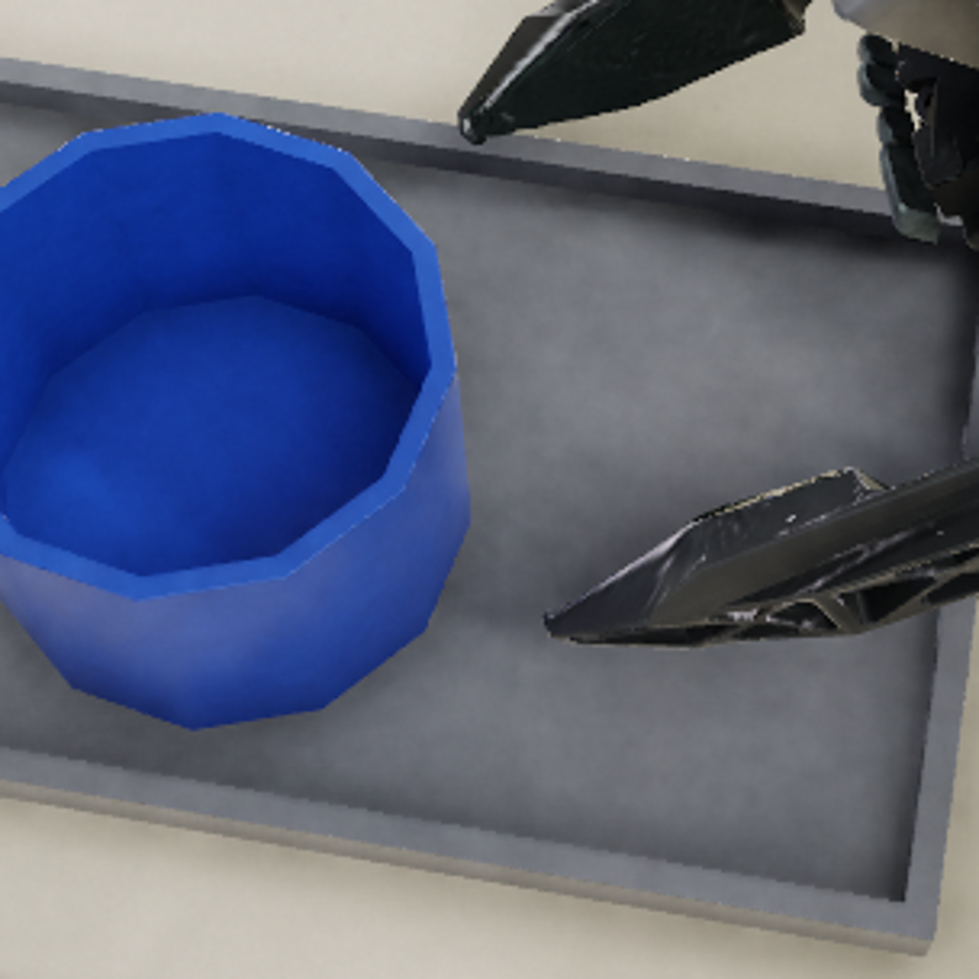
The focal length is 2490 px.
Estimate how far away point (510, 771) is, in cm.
38.1
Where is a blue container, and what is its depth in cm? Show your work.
Pixel: (223, 513)
Edge pixels: (144, 122), (234, 723)
Apparent size = √((234 − 144)² + (723 − 122)²) = 608 px
True size ≈ 9.0 cm
Depth = focal length × true size ÷ apparent size = 2490 × 9.0 ÷ 608 = 36.9 cm
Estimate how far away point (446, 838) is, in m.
0.370
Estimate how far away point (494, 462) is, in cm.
40.2
